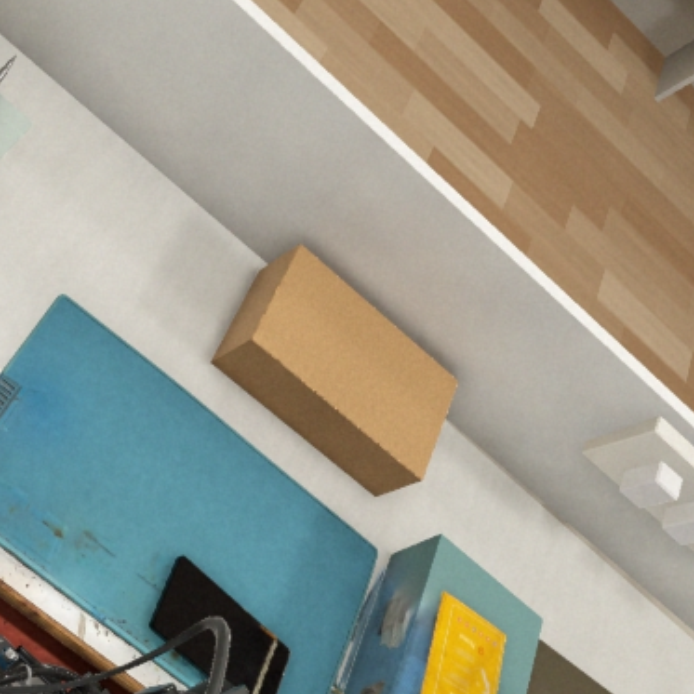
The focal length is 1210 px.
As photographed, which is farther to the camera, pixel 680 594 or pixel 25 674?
pixel 680 594

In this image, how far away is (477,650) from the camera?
1220mm

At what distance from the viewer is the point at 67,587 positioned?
41.49 inches

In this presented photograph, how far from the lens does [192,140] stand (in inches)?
48.50

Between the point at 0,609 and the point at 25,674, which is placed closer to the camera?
the point at 25,674

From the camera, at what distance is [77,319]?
3.779ft

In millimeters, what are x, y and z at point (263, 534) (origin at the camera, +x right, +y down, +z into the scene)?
(-84, 187, 1209)

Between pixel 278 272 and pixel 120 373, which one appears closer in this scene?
pixel 120 373

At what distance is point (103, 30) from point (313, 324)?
1.179 ft

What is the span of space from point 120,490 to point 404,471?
0.31 metres

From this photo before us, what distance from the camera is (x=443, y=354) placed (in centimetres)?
135.2

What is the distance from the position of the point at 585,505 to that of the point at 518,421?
0.504ft

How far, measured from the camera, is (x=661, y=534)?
1464mm

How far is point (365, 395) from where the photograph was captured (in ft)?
4.13

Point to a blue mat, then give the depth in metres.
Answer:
(105, 533), 1.095 metres

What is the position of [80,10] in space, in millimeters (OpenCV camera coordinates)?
(-257, -326, 1150)

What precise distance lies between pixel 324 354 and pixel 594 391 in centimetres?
29.5

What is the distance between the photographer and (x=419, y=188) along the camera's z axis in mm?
1184
